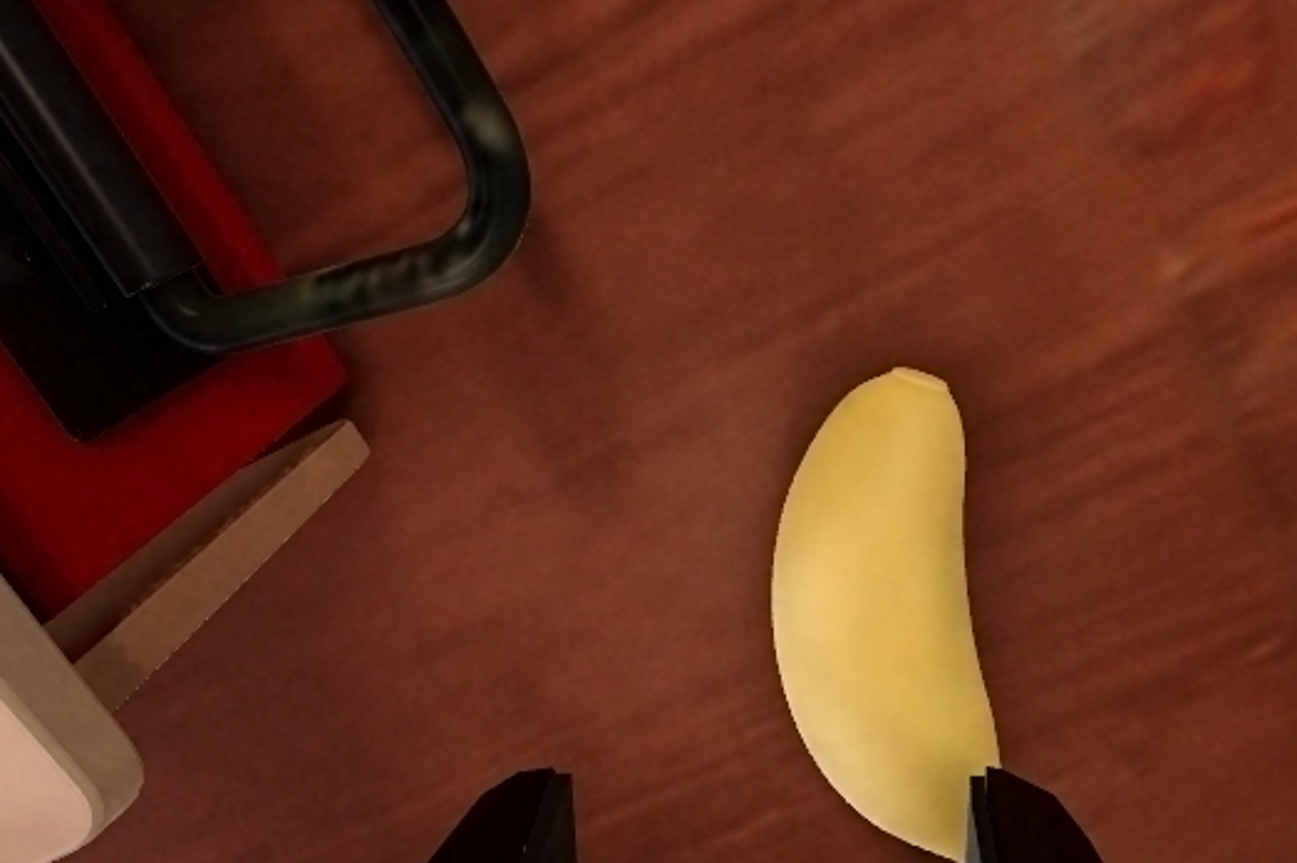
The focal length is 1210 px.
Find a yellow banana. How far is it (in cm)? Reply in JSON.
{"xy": [871, 683], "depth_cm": 19.0}
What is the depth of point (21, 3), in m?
0.15
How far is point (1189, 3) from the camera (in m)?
0.19
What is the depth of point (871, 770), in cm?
19.5
